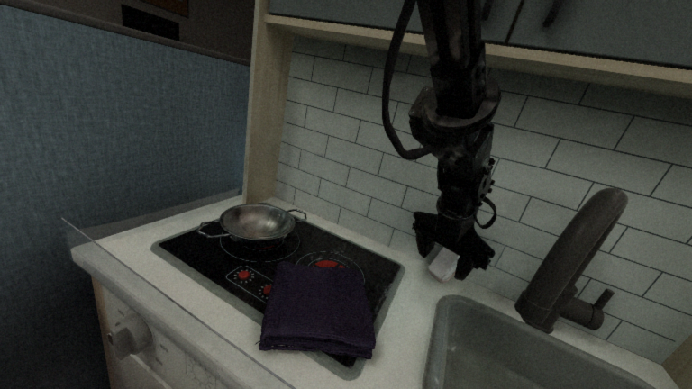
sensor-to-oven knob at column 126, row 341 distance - 25.9 cm
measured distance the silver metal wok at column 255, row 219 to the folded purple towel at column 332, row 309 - 20.2 cm
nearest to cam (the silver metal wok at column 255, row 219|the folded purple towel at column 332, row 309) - the folded purple towel
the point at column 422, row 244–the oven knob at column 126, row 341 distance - 34.5 cm
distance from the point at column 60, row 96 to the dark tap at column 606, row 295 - 65.9 cm
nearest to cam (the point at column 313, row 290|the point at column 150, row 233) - the point at column 313, row 290
